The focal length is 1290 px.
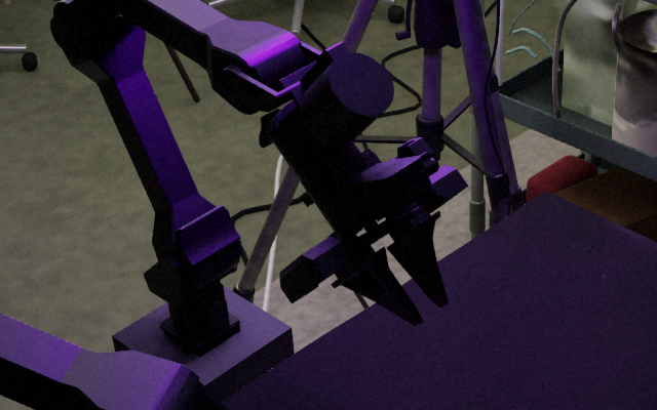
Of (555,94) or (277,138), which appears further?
(555,94)

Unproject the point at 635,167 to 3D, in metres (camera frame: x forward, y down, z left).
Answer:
(2.335, -0.068, -0.555)

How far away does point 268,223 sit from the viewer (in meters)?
1.813

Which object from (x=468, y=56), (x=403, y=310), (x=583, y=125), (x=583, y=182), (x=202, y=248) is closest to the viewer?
(x=403, y=310)

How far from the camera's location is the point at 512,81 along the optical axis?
258.4cm

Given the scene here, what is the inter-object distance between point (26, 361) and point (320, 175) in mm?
327

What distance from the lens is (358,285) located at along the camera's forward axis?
3.583 feet

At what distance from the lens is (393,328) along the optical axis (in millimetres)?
1397

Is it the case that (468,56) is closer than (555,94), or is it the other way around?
(468,56)

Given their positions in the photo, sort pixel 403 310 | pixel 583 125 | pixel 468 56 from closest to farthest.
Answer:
pixel 403 310 < pixel 468 56 < pixel 583 125

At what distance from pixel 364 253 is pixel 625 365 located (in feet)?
1.308

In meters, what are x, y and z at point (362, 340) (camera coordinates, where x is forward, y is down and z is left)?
(1.383, 0.145, -0.037)

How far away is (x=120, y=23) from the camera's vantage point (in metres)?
1.269

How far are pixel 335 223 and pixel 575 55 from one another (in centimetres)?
147.0

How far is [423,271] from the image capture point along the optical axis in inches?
43.50

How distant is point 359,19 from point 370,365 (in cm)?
47.2

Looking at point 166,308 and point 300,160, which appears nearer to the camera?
point 300,160

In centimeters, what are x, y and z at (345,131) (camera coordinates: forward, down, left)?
(104.0, -5.9, -1.4)

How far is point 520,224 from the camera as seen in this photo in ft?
5.053

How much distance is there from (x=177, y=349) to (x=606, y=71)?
4.224 feet

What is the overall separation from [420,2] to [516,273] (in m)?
0.361

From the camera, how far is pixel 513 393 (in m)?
1.301

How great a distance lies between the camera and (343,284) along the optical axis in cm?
109.7
